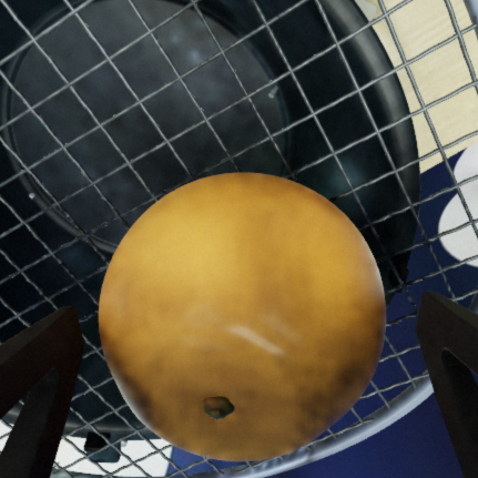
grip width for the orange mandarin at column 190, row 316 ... 6.6 cm
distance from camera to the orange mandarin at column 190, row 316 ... 8.5 cm
